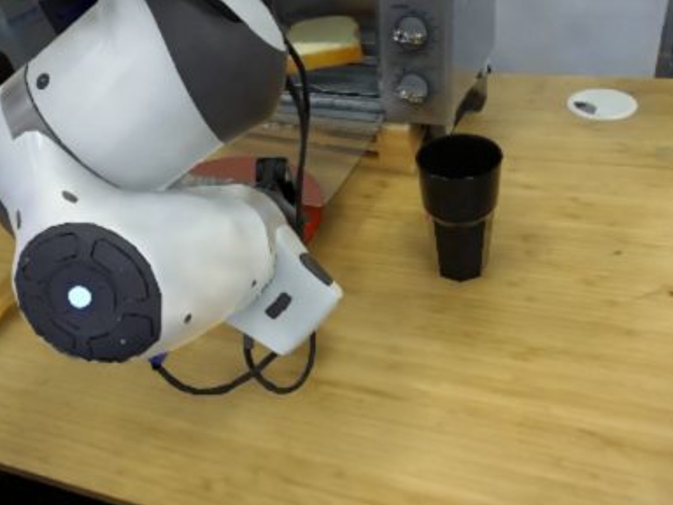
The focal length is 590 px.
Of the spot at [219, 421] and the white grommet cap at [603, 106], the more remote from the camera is the white grommet cap at [603, 106].
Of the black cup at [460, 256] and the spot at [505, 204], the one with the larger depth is the spot at [505, 204].
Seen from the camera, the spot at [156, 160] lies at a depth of 0.31 m.
